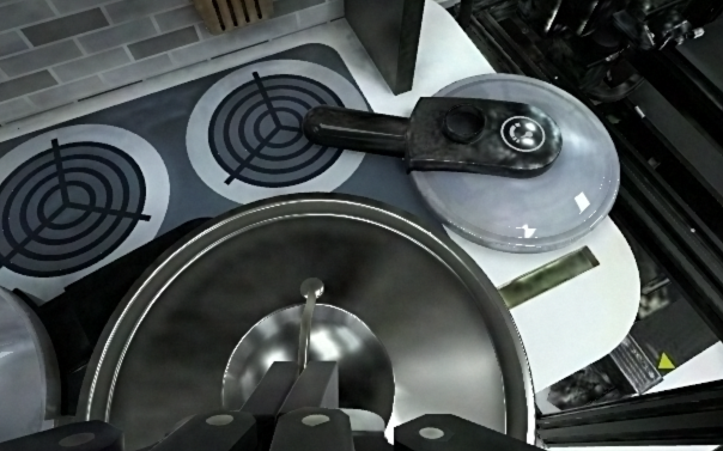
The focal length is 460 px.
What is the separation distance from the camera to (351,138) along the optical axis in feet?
0.923

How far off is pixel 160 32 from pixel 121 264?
185 millimetres

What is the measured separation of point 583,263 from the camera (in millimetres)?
265

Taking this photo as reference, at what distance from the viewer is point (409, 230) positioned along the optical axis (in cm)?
14.6

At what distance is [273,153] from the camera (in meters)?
0.290

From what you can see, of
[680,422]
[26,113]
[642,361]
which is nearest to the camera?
[26,113]

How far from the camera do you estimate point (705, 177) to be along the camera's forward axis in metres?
0.390

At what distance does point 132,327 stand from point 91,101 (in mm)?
236

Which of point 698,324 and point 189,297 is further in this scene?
point 698,324

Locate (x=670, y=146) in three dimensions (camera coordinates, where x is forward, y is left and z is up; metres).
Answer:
(0.407, -0.275, 0.070)

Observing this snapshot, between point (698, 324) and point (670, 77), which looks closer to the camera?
point (670, 77)

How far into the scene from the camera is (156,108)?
1.003 feet

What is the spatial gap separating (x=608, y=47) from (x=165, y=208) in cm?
34.1

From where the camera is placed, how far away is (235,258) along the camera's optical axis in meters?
0.144

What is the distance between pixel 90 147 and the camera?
0.292 m

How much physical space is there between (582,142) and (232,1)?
228 millimetres

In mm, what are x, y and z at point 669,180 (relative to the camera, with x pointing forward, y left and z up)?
(437, -295, 43)

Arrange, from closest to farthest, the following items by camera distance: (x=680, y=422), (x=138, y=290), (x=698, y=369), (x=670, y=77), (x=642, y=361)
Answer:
(x=138, y=290) → (x=670, y=77) → (x=680, y=422) → (x=642, y=361) → (x=698, y=369)

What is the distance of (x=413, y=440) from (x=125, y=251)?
0.242 m

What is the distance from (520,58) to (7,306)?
38.1 cm

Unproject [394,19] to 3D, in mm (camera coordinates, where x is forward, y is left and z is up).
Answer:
(266, -19, 118)

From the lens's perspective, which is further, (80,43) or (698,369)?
(698,369)

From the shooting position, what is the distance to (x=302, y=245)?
0.475 feet
